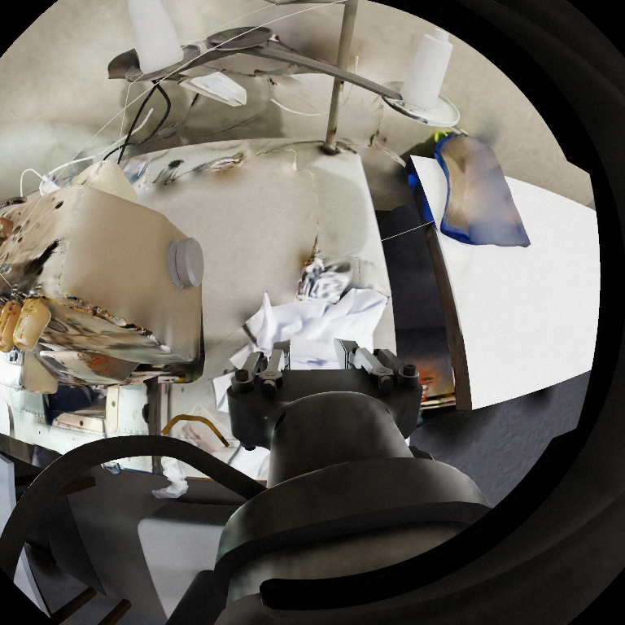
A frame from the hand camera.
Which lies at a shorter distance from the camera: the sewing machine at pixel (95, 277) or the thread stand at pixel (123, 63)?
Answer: I'd say the sewing machine.
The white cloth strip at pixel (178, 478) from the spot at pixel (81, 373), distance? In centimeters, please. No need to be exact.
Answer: Somewhere around 16 centimeters.
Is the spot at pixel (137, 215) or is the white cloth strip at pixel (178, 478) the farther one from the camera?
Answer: I think the white cloth strip at pixel (178, 478).
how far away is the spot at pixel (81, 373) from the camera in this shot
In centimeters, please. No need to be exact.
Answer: The depth is 22 centimeters.
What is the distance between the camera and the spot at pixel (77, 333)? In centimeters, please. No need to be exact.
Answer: It's 18 centimeters away.
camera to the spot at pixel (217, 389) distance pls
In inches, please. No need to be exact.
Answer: I'd estimate 12 inches.
